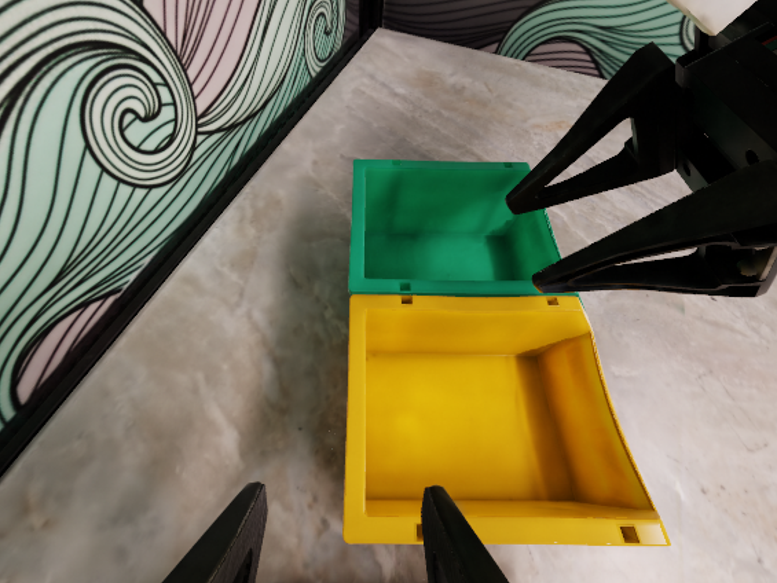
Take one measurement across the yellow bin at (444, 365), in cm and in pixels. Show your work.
Real size ~ 12.1 cm
Opposite edges: (506, 544), (509, 297)
Apparent size = sqrt((509 - 506)**2 + (544 - 297)**2) = 247 px
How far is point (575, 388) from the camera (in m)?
0.216
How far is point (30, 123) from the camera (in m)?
0.204
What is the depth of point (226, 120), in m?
0.356
